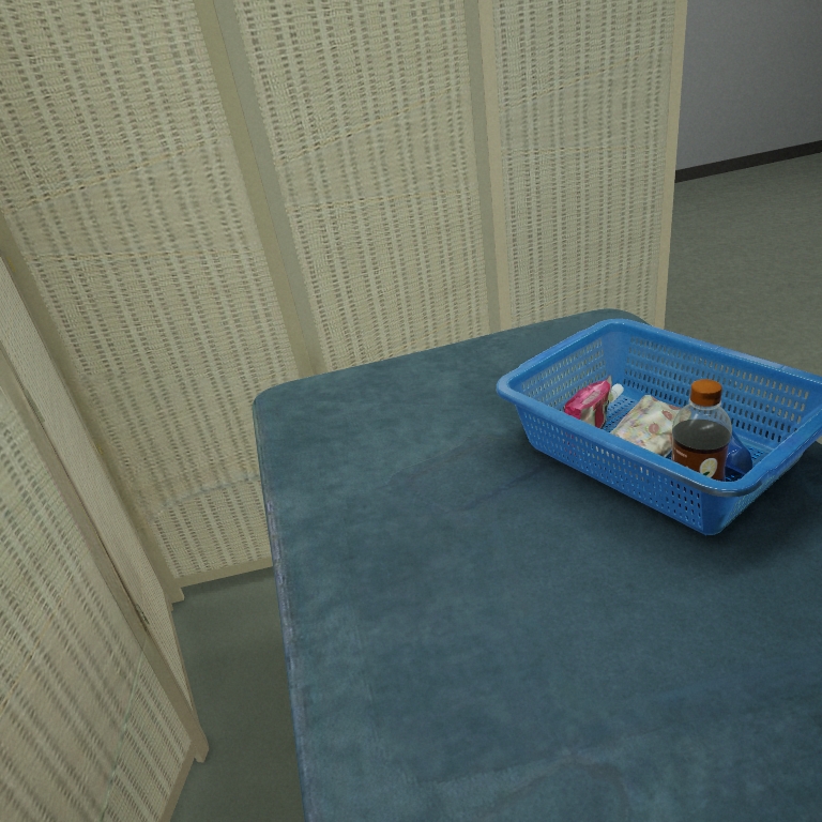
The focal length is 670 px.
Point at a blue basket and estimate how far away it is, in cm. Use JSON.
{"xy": [780, 459], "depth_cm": 68.7}
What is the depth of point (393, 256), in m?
1.524
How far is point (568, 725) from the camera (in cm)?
58.7
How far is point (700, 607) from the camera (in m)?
0.673
